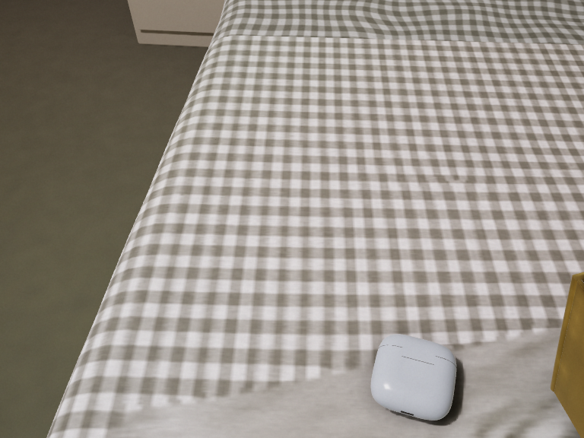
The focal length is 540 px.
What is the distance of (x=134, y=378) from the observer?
357 mm

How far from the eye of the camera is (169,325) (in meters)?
0.381

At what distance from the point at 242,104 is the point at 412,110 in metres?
0.170

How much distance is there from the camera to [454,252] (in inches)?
16.42

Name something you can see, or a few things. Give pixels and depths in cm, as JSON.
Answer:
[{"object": "white rounded case", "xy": [420, 363], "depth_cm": 33.4}]

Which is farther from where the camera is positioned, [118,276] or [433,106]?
[433,106]

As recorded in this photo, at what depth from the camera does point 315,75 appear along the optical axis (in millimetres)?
577

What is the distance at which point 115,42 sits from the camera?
1.882 meters

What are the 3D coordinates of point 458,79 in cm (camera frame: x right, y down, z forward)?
(17.7, -14.8, 57.4)

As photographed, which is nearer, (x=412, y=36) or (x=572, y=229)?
(x=572, y=229)

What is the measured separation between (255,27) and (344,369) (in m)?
0.438

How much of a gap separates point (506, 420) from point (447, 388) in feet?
0.147

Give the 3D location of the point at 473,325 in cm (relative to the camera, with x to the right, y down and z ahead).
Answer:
(12.6, 7.4, 37.5)

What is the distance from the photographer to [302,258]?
41.7 cm

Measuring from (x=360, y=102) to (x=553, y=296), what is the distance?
26.4cm

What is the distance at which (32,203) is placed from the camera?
139.0cm

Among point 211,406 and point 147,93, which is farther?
point 147,93

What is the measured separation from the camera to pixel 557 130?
52.1 cm
